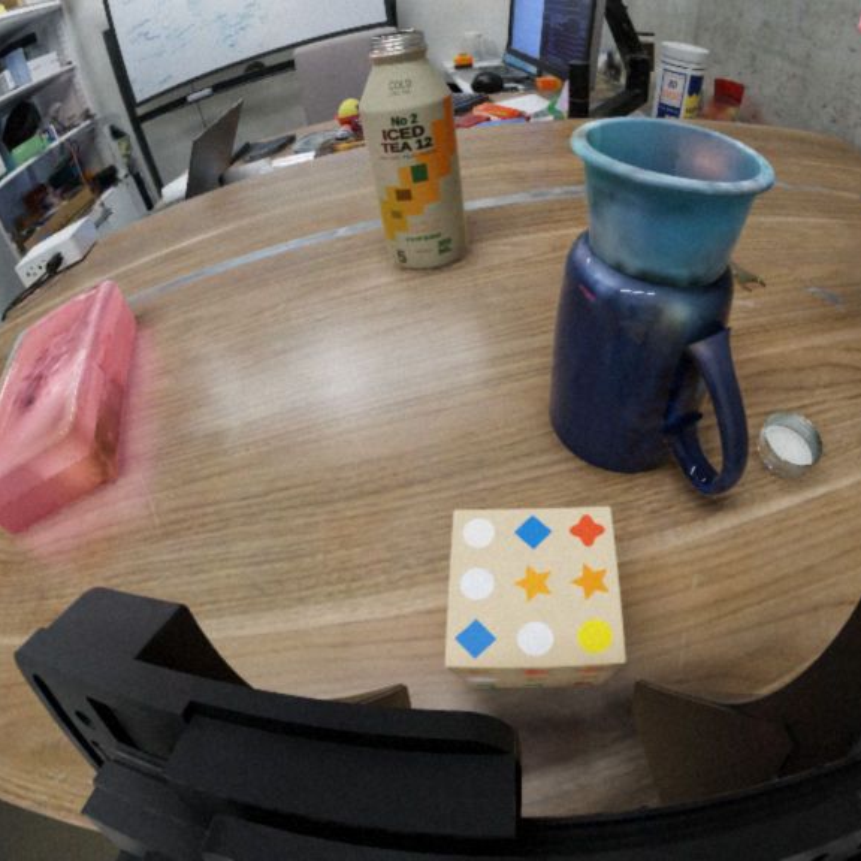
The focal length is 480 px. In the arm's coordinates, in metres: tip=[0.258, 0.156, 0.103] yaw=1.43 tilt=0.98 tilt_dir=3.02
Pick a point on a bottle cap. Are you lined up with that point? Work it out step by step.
Bottle cap: at (795, 434)
Going straight down, the gripper lands at: (522, 706)
Offset right in the image ≈ 0.165 m
Offset up in the image ≈ 0.132 m
Image right, in the arm's axes = (cos(yaw), sin(yaw)) = (cos(1.43), sin(1.43)) = (0.140, 0.990)
Image up, in the arm's axes = (-sin(yaw), cos(yaw)) = (-0.990, 0.140)
Move = offset right × image right + offset up × image up = 0.165 × (0.140, 0.990) + 0.132 × (-0.990, 0.140) = (-0.108, 0.182) m
New position = tip + move = (0.258, 0.156) + (-0.108, 0.182) = (0.150, 0.338) m
Distance to move = √((-0.108)² + 0.182²) = 0.212 m
Lined up (within 0.02 m)? 0.212 ≥ 0.02, so no
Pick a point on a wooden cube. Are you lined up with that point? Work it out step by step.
Wooden cube: at (538, 634)
Going straight down, the gripper lands at: (522, 706)
Offset right in the image ≈ 0.006 m
Offset up in the image ≈ 0.019 m
Image right, in the arm's axes = (cos(yaw), sin(yaw)) = (cos(1.43), sin(1.43)) = (0.140, 0.990)
Image up, in the arm's axes = (-sin(yaw), cos(yaw)) = (-0.990, 0.140)
Move = offset right × image right + offset up × image up = 0.006 × (0.140, 0.990) + 0.019 × (-0.990, 0.140) = (-0.018, 0.009) m
New position = tip + move = (0.258, 0.156) + (-0.018, 0.009) = (0.240, 0.165) m
Distance to move = √((-0.018)² + 0.009²) = 0.02012 m
Lined up (within 0.02 m)? 0.02012 ≥ 0.02, so no
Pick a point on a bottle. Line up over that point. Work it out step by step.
Bottle: at (393, 124)
Going straight down, the gripper lands at: (522, 706)
Offset right in the image ≈ -0.073 m
Offset up in the image ≈ 0.300 m
Image right, in the arm's axes = (cos(yaw), sin(yaw)) = (cos(1.43), sin(1.43)) = (0.140, 0.990)
Image up, in the arm's axes = (-sin(yaw), cos(yaw)) = (-0.990, 0.140)
Move = offset right × image right + offset up × image up = -0.073 × (0.140, 0.990) + 0.300 × (-0.990, 0.140) = (-0.307, -0.030) m
New position = tip + move = (0.258, 0.156) + (-0.307, -0.030) = (-0.049, 0.126) m
Distance to move = √((-0.307)² + (-0.030)²) = 0.308 m
Lined up to begin with (within 0.02 m)? 0.308 ≥ 0.02, so no
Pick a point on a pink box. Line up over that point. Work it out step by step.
Pink box: at (32, 444)
Going straight down, the gripper lands at: (522, 706)
Offset right in the image ≈ -0.303 m
Offset up in the image ≈ 0.098 m
Image right, in the arm's axes = (cos(yaw), sin(yaw)) = (cos(1.43), sin(1.43)) = (0.140, 0.990)
Image up, in the arm's axes = (-sin(yaw), cos(yaw)) = (-0.990, 0.140)
Move = offset right × image right + offset up × image up = -0.303 × (0.140, 0.990) + 0.098 × (-0.990, 0.140) = (-0.139, -0.286) m
New position = tip + move = (0.258, 0.156) + (-0.139, -0.286) = (0.119, -0.130) m
Distance to move = √((-0.139)² + (-0.286)²) = 0.318 m
Lined up to begin with (within 0.02 m)? 0.318 ≥ 0.02, so no
